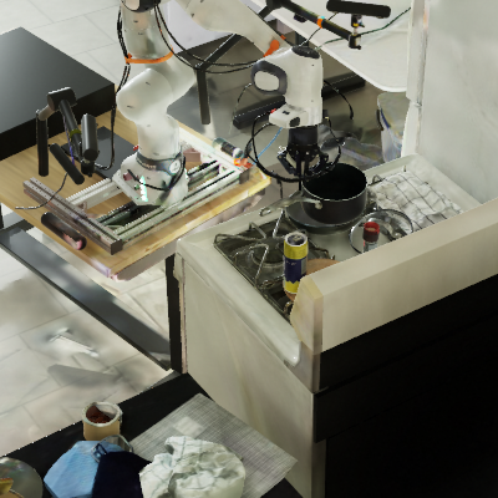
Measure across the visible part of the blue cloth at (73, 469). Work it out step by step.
Actual size ~ 10.3 cm
Endpoints: (49, 469), (96, 469)
Apparent size = 96 - 49 = 47 px
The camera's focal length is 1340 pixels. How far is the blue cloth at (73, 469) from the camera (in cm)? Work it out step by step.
Depth = focal length * actual size / apparent size = 1340 * 10.3 / 47 = 293.7 cm
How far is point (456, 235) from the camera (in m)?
3.020
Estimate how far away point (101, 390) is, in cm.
421.9
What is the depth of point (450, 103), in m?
3.568
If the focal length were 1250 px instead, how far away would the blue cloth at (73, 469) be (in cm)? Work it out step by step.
Depth = focal length * actual size / apparent size = 1250 * 10.3 / 47 = 273.9 cm
